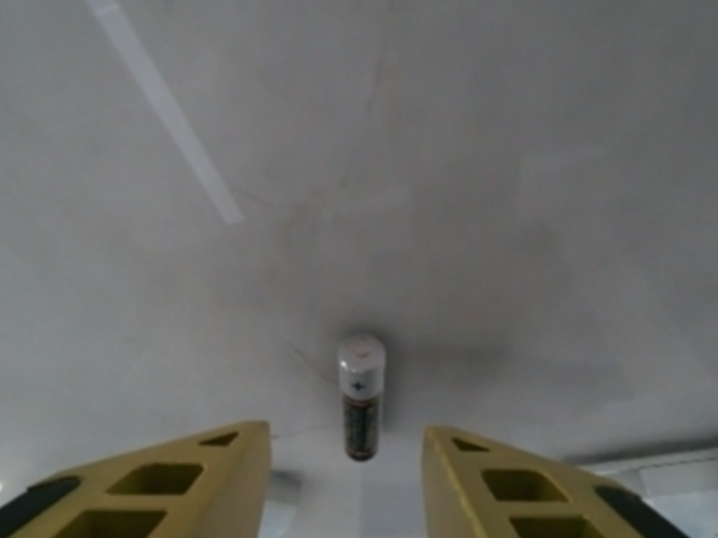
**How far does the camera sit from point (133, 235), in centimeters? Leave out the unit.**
7.9

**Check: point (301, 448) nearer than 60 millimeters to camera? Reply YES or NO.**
NO.

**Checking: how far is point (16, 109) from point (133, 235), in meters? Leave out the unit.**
0.024

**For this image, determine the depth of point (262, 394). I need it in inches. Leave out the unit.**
4.4

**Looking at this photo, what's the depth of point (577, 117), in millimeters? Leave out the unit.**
61

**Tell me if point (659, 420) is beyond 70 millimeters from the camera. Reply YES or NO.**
YES.

